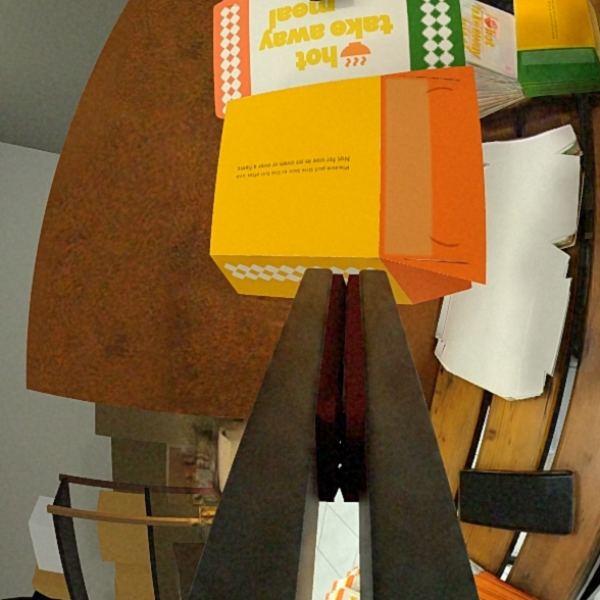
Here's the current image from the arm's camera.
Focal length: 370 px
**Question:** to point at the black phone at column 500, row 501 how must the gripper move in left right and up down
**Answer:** right 18.1cm, then down 35.4cm

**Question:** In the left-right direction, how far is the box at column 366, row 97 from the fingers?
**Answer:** right 0.9cm

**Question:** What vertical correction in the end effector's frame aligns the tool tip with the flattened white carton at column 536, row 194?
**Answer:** down 2.6cm

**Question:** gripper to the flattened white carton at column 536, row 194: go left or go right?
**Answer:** right

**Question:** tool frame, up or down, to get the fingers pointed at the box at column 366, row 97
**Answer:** up

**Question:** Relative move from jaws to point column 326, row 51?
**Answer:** left 1.5cm, then up 8.9cm, then forward 17.5cm

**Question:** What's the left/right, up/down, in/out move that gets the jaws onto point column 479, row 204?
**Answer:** right 5.7cm, then up 0.6cm, then forward 8.6cm

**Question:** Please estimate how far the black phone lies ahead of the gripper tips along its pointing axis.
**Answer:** 16.2cm

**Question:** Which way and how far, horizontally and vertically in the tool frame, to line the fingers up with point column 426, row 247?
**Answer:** right 3.3cm, then down 1.2cm

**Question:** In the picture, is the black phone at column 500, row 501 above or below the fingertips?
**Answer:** below

